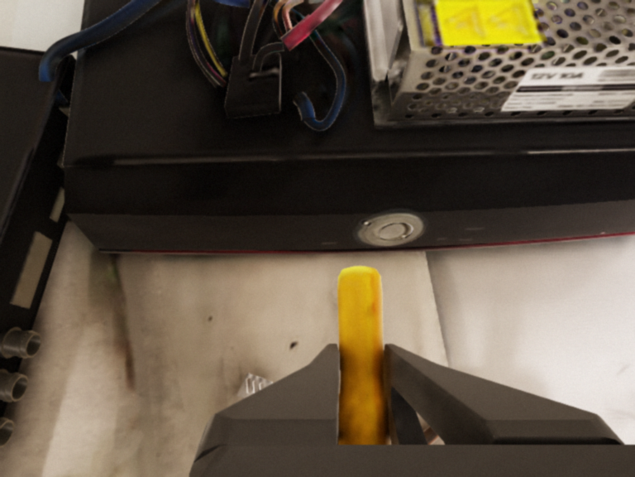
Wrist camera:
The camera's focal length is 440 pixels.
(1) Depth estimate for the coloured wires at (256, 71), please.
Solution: 17.5 cm
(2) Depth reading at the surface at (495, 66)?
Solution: 14.6 cm
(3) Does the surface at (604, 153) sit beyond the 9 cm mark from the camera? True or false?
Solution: true
